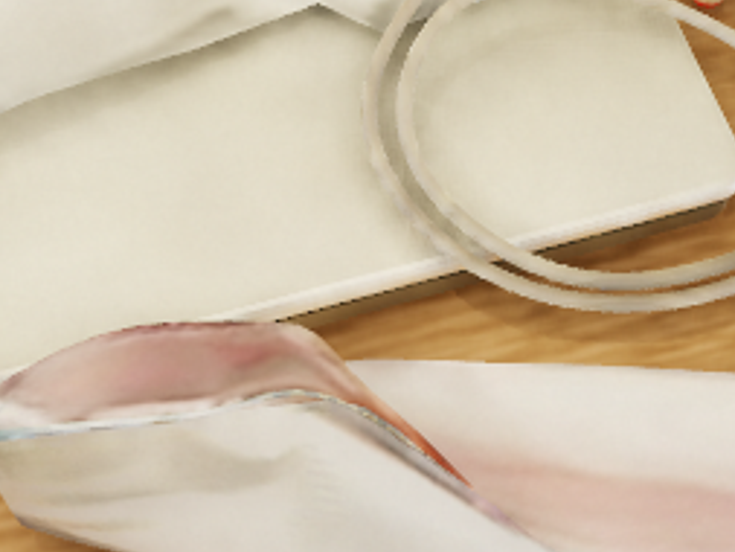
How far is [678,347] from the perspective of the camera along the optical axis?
35.0 centimetres

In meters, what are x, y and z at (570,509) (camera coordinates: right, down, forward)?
(0.048, 0.056, 0.327)

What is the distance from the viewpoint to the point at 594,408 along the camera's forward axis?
340mm

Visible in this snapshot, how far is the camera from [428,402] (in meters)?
0.34

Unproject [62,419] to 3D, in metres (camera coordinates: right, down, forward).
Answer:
(-0.064, 0.030, 0.289)

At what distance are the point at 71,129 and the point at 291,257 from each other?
7.4cm

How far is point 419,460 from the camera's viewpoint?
30.3 cm

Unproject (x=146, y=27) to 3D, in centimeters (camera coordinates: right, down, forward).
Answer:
(-6.1, -6.9, 37.8)

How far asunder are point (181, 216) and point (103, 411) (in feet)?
0.26

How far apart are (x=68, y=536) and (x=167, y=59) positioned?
5.47 inches

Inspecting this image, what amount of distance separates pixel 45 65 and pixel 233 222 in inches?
2.62

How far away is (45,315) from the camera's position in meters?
0.34

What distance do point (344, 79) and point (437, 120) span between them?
0.096 feet

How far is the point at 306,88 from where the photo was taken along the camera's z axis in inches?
14.88

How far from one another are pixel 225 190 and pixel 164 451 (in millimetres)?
88

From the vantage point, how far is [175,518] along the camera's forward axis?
0.31 m

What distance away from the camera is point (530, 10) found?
389 millimetres

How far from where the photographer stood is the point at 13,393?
0.966ft
